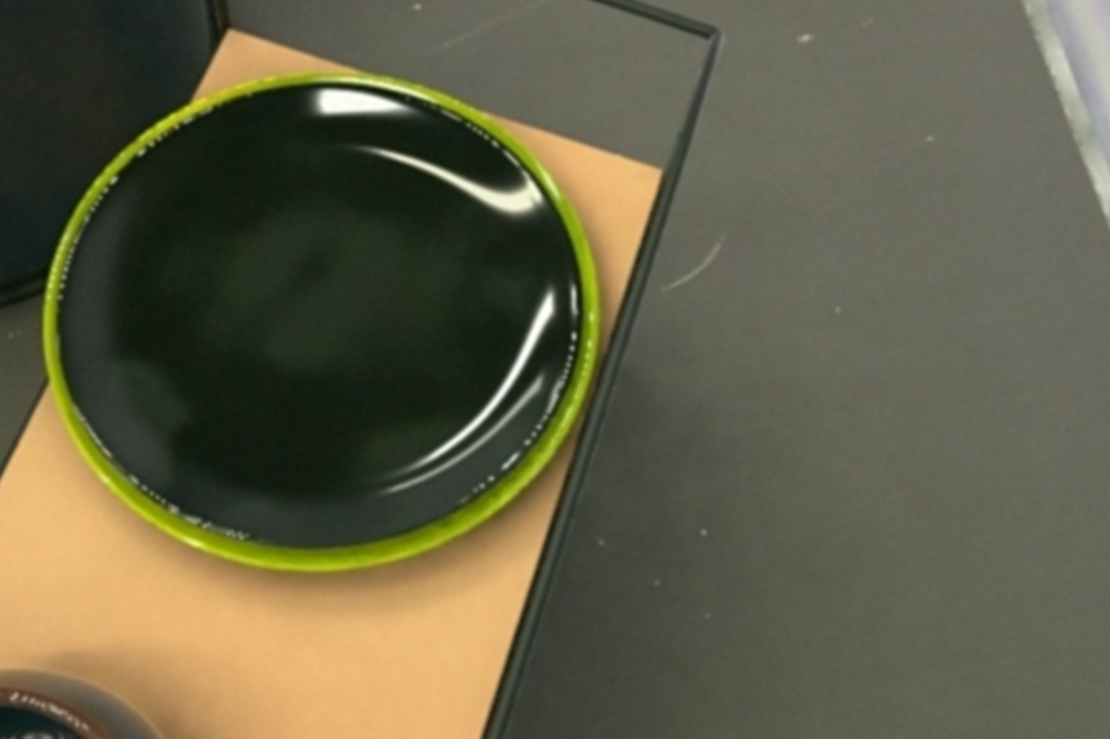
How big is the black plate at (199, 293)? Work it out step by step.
Real size ≈ 15.1 cm
Edges: (55, 316), (584, 316)
Apparent size = 584 - 55 = 529 px
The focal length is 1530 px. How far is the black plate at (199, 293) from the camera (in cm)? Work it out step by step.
Depth = focal length · real size / apparent size = 1530 · 15.1 / 529 = 43.7 cm
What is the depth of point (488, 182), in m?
0.47
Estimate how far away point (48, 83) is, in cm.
52.9
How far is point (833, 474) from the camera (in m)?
0.65
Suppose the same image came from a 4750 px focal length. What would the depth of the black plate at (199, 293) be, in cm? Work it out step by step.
Depth = focal length · real size / apparent size = 4750 · 15.1 / 529 = 135.6 cm
